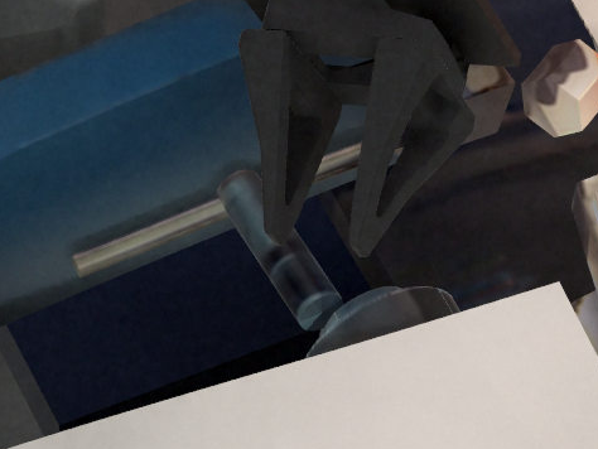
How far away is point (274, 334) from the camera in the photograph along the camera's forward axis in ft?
5.217

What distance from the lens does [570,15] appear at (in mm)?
1555

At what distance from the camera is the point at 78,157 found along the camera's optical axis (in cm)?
123.0

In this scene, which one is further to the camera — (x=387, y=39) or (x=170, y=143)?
(x=170, y=143)

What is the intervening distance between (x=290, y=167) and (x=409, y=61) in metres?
0.075

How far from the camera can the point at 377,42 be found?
1063mm

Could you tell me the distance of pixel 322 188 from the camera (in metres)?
1.360

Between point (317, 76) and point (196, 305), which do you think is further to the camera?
point (196, 305)

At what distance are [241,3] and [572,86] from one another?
0.553 feet

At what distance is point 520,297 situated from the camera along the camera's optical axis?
3.913 feet

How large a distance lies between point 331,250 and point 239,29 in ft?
1.327

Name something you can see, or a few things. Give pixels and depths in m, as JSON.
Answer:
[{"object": "white rectangular sheet", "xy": [514, 366], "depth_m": 1.174}]

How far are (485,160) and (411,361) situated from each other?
0.343 metres

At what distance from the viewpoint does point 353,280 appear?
1613mm

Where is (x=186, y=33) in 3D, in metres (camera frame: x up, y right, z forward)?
(0.084, -0.050, 1.232)

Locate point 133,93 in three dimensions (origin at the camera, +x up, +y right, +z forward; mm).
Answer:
(57, -72, 1216)

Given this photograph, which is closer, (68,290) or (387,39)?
(387,39)

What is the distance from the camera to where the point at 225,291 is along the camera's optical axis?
1604mm
